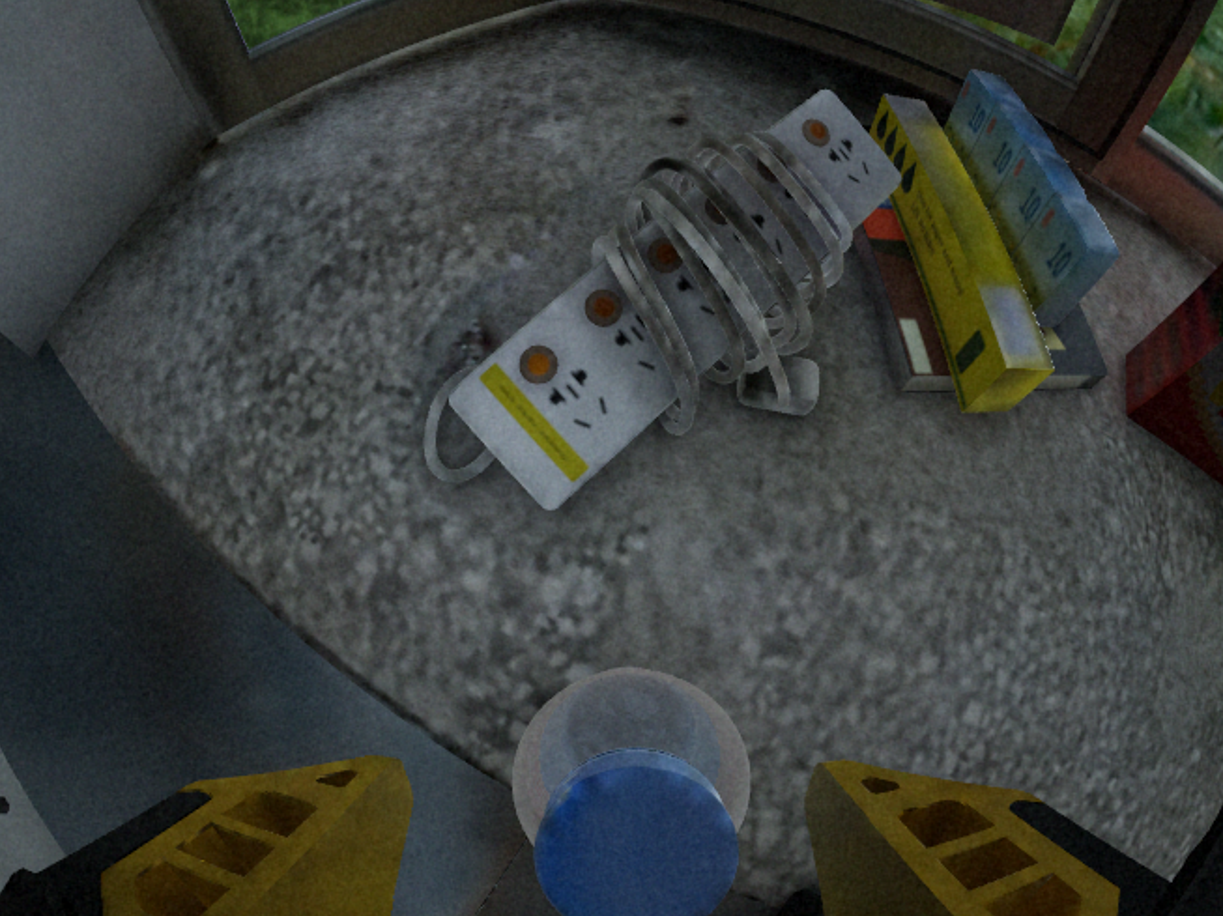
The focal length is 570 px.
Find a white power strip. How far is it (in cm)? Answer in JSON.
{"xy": [646, 288], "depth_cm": 27.7}
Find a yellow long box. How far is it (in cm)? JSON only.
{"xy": [995, 301], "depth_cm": 28.1}
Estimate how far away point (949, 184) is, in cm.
32.8
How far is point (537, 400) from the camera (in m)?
0.284
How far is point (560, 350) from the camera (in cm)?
28.6
